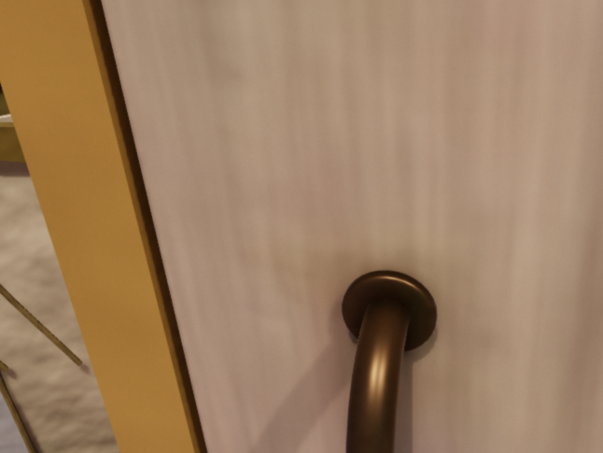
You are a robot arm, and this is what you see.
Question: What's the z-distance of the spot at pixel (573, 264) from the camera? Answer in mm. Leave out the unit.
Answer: 111

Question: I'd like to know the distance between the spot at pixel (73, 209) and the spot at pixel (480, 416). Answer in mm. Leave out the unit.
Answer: 90

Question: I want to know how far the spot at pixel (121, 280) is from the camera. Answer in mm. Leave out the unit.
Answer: 142

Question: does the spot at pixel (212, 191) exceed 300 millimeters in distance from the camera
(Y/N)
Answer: N

